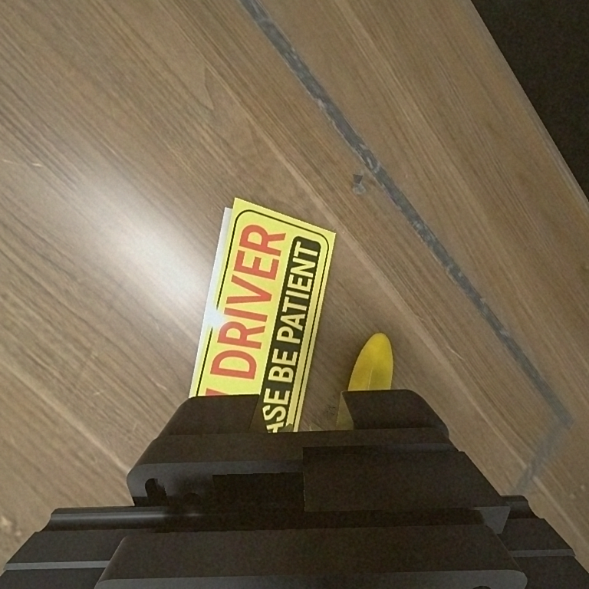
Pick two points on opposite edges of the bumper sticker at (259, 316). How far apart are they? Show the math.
Physical size ≈ 10.0 cm
Edges: (211, 306), (316, 329)
Apparent size = √((316 - 211)² + (329 - 306)²) = 107 px
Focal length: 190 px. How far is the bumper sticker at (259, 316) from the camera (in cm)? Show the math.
Depth = focal length · physical size / apparent size = 190 · 10.0 / 107 = 17.8 cm
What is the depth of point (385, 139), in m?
0.211
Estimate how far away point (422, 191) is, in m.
0.219
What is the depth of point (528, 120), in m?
0.256
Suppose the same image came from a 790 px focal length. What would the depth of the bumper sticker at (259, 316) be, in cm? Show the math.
Depth = focal length · physical size / apparent size = 790 · 10.0 / 107 = 73.8 cm
